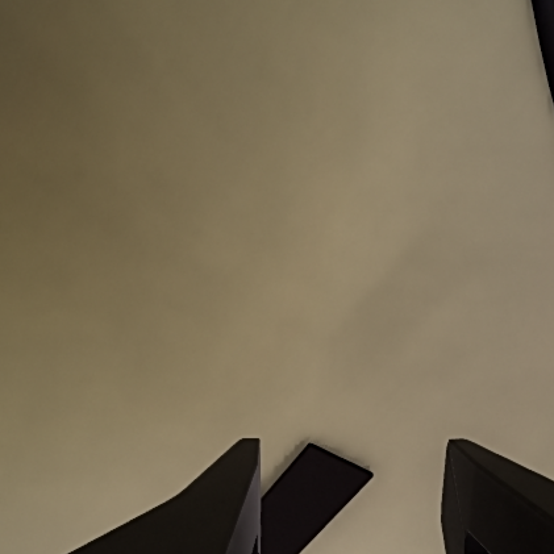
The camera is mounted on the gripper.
farther item, point (219,517) vs the black strip at (309,482): the black strip at (309,482)
lens-to-point (250,130) distance: 0.131 m
depth at point (248,412): 0.162 m
depth to point (182,330): 0.152 m
point (500,462) camera range: 0.104 m
